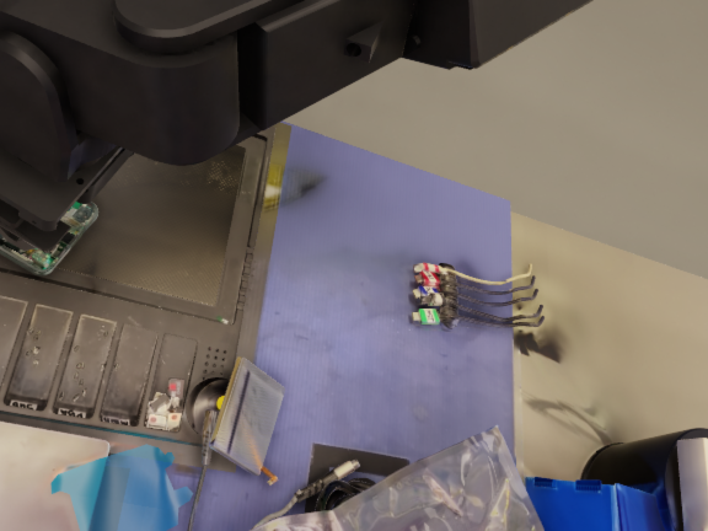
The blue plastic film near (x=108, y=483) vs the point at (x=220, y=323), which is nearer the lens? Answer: the blue plastic film near (x=108, y=483)
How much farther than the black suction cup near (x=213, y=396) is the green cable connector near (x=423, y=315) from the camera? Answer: 120 mm
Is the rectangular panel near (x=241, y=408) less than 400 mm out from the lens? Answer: no
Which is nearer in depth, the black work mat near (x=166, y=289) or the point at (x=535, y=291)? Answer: the black work mat near (x=166, y=289)
